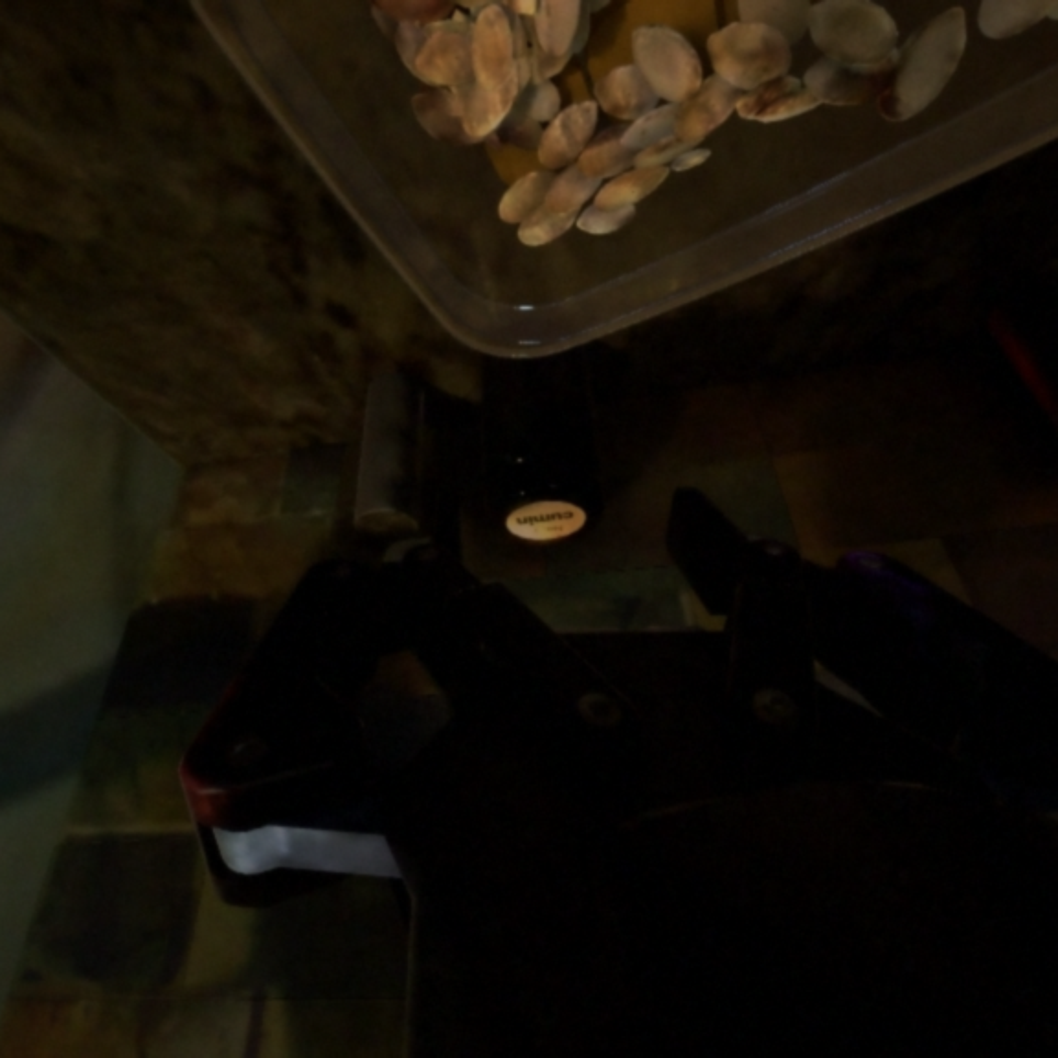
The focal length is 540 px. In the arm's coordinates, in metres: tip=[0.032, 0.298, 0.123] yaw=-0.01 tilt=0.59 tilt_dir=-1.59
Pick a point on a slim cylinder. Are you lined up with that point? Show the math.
Slim cylinder: at (390, 472)
Going straight down, the gripper lands at: (538, 295)
Offset right in the image ~ -0.063 m
Offset up in the image ~ -0.044 m
Image right, in the arm's axes = (cos(yaw), sin(yaw)) = (cos(-0.01), sin(-0.01)) = (1.000, -0.010)
Image up, in the arm's axes = (-sin(yaw), cos(yaw)) = (0.010, 1.000)
Move = offset right * image right + offset up * image up = -0.063 * (1.000, -0.010) + (-0.044) * (0.010, 1.000) = (-0.063, -0.043) m
Target = tip + move = (0.032, 0.298) + (-0.063, -0.043) = (-0.031, 0.255) m
Distance to move = sqrt((-0.063)**2 + (-0.043)**2) = 0.076 m
Lined up (within 0.02 m)? 0.076 >= 0.02, so no
